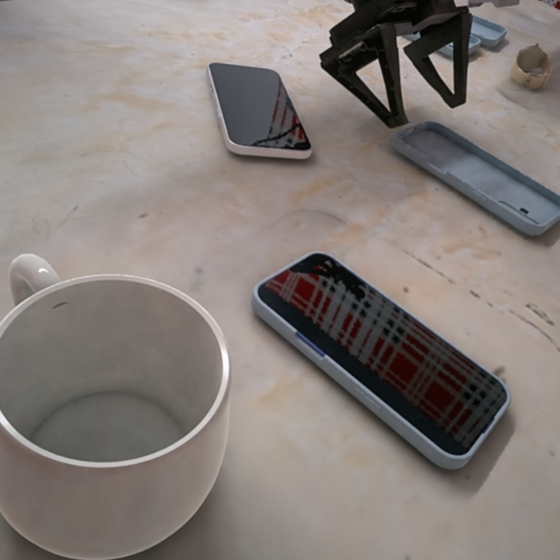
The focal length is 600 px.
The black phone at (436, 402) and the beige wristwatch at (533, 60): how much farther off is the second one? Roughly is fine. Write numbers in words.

Forty-one centimetres.

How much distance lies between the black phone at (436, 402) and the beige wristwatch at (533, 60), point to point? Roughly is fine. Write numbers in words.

Fifty-seven centimetres.

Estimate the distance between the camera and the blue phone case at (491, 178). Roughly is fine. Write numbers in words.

Fifty-three centimetres.

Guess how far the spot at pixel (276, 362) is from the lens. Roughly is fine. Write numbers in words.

Thirty-three centimetres.

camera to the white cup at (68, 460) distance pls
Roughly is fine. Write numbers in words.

Nineteen centimetres.

